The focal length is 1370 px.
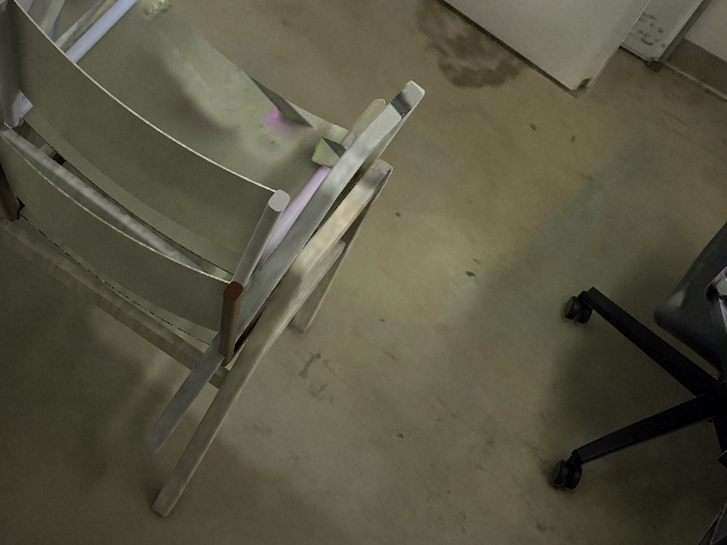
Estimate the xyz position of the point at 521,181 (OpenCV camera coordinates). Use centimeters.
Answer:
(37.0, -21.4, 319.6)

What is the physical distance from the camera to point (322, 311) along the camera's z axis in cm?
283.6

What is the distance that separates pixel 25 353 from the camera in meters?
2.586

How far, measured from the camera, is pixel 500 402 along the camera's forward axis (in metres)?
2.848

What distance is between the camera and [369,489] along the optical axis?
2650 mm

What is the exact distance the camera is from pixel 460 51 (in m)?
3.362

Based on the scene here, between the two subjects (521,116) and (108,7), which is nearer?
(108,7)

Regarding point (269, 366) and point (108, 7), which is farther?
point (269, 366)

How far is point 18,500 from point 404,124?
4.169 feet

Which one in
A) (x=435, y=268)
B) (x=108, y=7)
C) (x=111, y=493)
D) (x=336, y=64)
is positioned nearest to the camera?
(x=108, y=7)

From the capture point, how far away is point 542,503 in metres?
2.749

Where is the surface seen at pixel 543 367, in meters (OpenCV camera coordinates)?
(0.386, 0.203, 2.930)

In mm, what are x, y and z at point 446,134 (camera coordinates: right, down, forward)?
(195, -323, 3203)

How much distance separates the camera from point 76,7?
263.3 centimetres

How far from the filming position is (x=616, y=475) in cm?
283.9

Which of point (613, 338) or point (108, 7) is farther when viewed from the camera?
point (613, 338)

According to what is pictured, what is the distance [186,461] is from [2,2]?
961 mm

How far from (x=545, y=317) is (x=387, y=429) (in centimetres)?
49.3

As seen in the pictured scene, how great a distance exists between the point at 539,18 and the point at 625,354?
853 millimetres

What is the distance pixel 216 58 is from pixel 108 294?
17.13 inches

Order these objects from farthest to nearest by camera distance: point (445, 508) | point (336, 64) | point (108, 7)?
point (336, 64), point (445, 508), point (108, 7)

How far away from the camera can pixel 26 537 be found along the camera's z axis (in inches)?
94.53

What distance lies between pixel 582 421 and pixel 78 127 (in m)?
1.395
